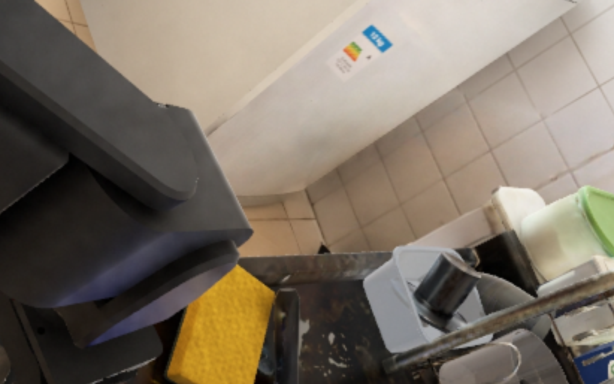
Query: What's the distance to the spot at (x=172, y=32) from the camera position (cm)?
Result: Looks like 176.6 centimeters.
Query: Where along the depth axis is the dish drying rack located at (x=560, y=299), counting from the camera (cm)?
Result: It's roughly 69.7 centimeters from the lens.
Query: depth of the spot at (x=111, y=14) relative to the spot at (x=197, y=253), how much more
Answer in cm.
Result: by 163.5 centimeters
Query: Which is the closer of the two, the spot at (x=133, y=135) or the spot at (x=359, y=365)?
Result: The spot at (x=133, y=135) is nearer the lens.
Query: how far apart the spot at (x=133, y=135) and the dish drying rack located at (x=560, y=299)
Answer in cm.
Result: Just about 56.4 centimeters.
